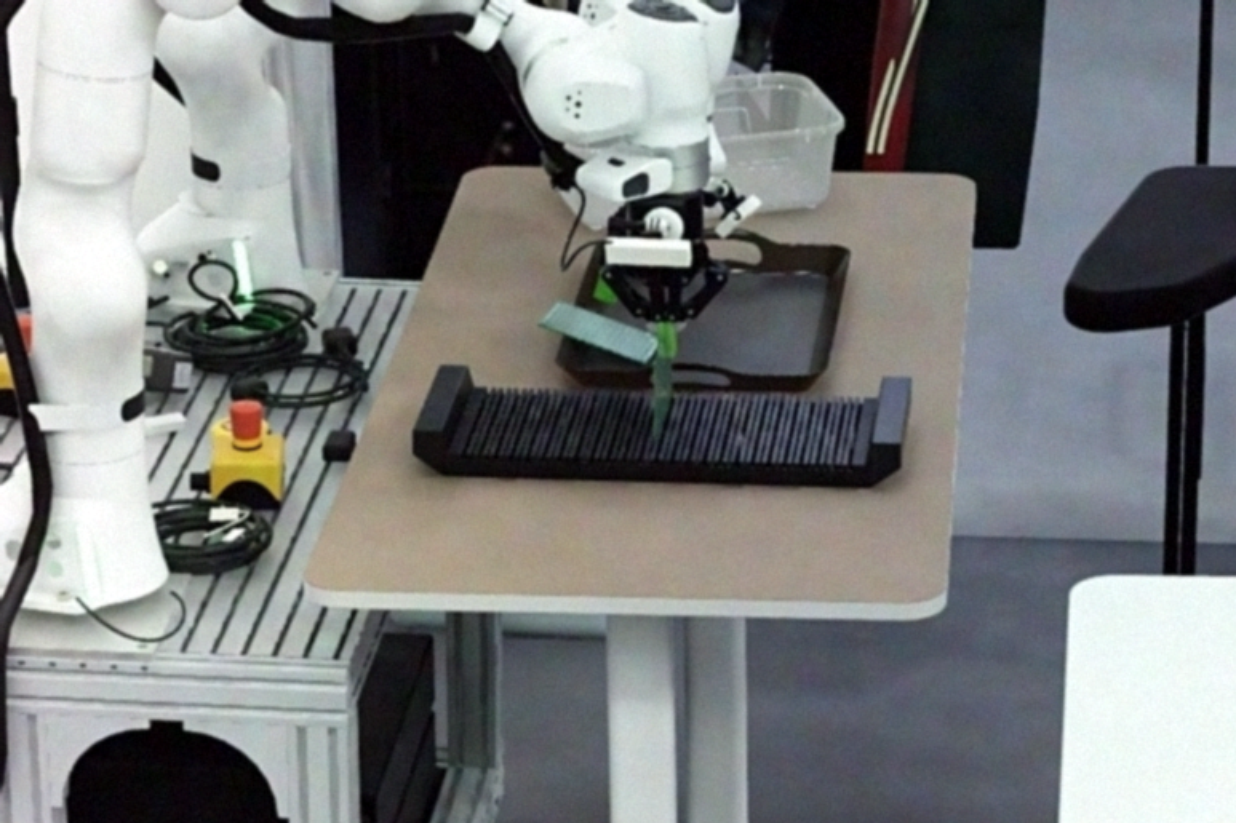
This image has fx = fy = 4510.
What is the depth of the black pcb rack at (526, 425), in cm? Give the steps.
Actual size ≈ 48.2 cm
Opposite edges: (417, 419), (906, 433)
Size in the image = sqrt((906 - 417)^2 + (433 - 419)^2) = 489 px
Distance from the camera = focal length * actual size / size in the image = 4510 * 48.2 / 489 = 444.5 cm
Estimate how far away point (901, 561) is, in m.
4.248
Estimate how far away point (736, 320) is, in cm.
482.1
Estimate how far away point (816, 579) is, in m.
4.212
